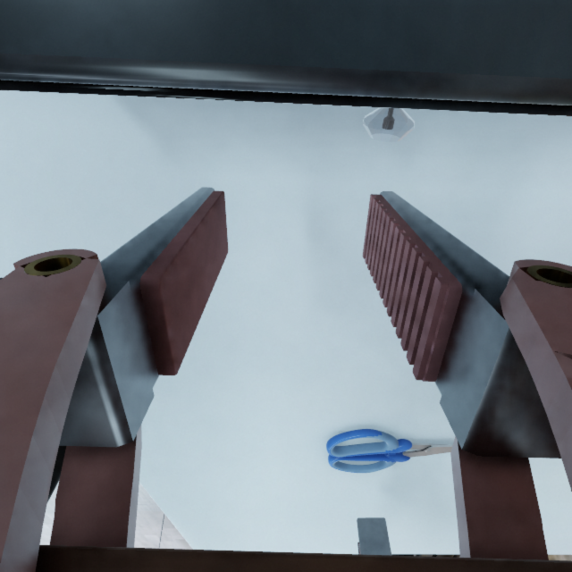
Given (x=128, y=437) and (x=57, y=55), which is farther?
(x=57, y=55)

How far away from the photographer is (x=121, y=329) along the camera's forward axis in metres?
0.047

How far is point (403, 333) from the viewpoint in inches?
2.73

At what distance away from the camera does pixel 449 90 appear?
0.086 meters

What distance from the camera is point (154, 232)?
67mm

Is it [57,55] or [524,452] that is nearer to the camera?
[524,452]

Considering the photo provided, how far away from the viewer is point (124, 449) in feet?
0.168

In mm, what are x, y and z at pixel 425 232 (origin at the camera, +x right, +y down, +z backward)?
(28, -11, -70)

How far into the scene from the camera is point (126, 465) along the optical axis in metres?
0.049

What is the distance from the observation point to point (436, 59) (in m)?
0.082

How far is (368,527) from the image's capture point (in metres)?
0.255

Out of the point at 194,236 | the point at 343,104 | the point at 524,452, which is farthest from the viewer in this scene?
the point at 343,104

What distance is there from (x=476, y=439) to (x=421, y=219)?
0.152 feet

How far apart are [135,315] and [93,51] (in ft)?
0.234

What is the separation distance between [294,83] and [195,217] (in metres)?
0.042

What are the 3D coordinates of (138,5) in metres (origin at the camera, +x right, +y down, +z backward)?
(-0.032, -0.062, -0.077)

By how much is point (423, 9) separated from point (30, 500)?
0.102m
